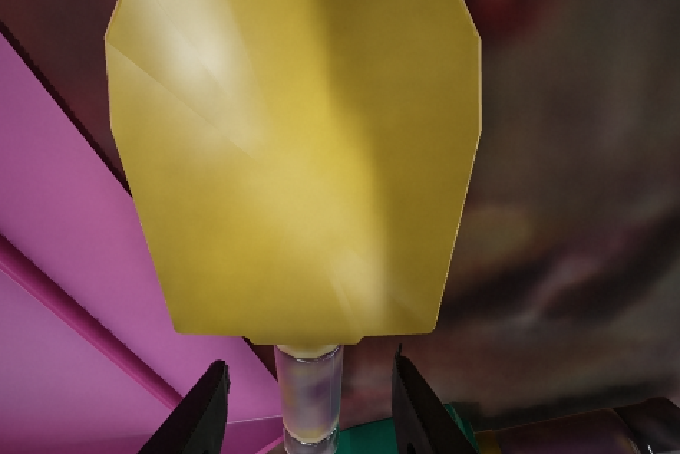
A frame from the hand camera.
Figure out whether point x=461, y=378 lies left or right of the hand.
right
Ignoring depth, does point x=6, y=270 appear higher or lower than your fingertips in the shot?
higher
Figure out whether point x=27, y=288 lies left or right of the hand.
left
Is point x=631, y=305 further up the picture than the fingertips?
yes
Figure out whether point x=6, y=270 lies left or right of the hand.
left
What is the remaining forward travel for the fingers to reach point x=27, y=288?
about 0.7 centimetres
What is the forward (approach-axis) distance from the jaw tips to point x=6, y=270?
about 0.6 centimetres
